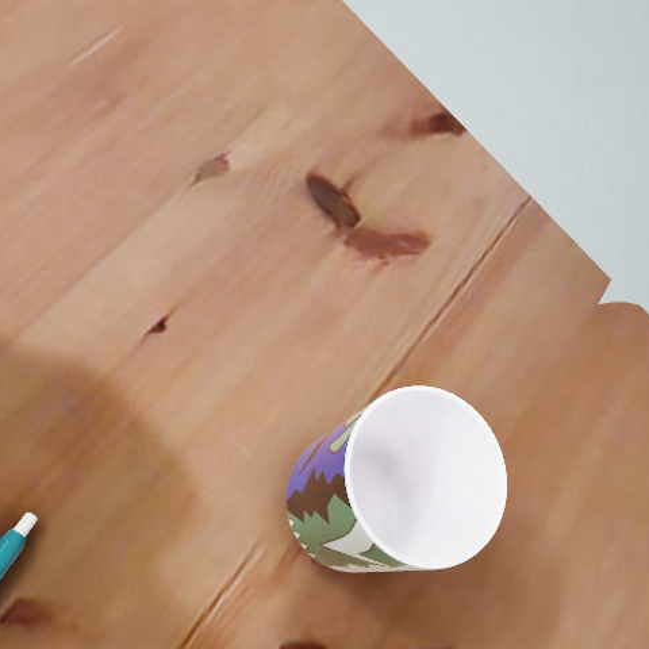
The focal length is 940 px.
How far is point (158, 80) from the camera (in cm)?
53.1
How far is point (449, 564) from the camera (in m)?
0.412
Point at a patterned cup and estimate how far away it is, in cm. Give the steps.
Pixel: (383, 510)
Edge pixels: (288, 483), (506, 475)
Span in pixels = sqrt((506 - 288)**2 + (483 - 475)**2) = 218 px
Real span ~ 11.1 cm
Depth = focal length * real span / span in pixels = 940 * 11.1 / 218 = 47.9 cm
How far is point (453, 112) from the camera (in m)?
1.594
